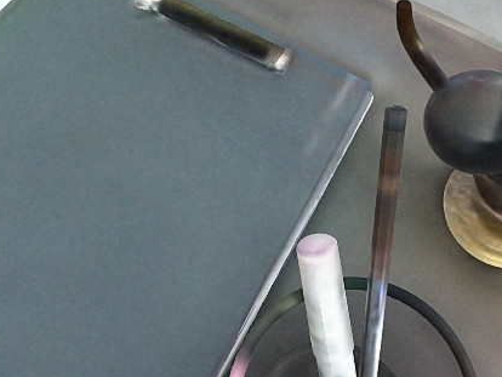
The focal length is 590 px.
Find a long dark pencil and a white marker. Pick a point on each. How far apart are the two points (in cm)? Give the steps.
Long dark pencil: pixel (381, 240), depth: about 20.8 cm
White marker: pixel (338, 367), depth: about 22.0 cm
Difference across the image: about 5.3 cm
Depth difference = 22.0 - 20.8 = 1.2 cm
Total distance = sqrt(difference across the image^2 + depth difference^2) = sqrt(5.3^2 + 1.2^2) = 5.4 cm
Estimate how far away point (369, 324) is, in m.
0.224
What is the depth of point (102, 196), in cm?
32.0
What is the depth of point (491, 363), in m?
0.303
